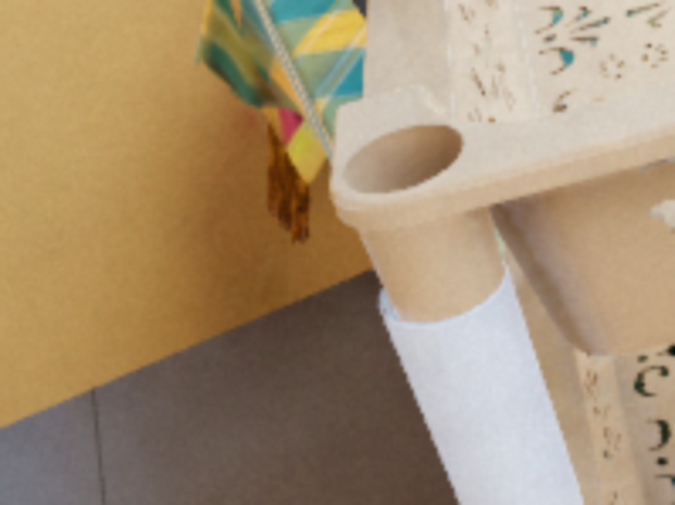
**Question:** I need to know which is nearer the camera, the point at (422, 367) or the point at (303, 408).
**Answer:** point at (422, 367)

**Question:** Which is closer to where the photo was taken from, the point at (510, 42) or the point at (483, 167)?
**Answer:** point at (483, 167)

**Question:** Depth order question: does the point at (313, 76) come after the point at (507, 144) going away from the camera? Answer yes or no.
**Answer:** yes

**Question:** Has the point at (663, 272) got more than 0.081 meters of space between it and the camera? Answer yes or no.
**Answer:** yes

